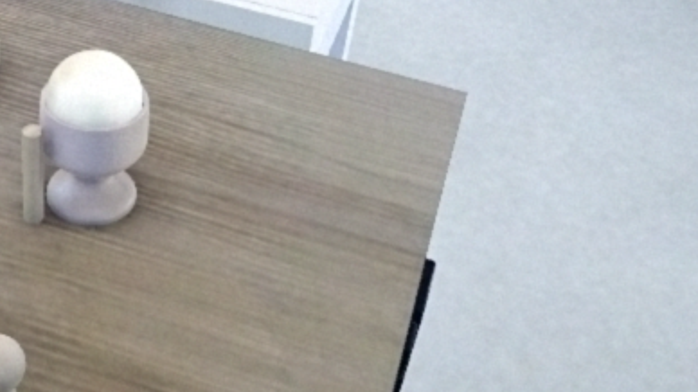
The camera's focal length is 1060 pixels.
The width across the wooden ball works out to 4.0 cm.
